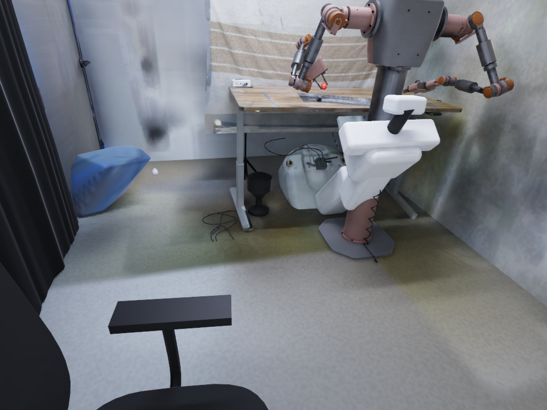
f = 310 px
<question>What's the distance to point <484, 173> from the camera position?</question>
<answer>6.7 feet</answer>
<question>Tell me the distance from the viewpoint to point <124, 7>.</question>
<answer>8.3 feet</answer>
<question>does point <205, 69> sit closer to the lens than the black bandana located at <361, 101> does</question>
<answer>nope</answer>
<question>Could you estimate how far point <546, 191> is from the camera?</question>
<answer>5.5 feet</answer>
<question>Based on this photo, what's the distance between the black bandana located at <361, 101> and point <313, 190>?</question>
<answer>2.7 feet</answer>
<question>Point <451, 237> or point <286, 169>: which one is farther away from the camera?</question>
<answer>point <286, 169></answer>
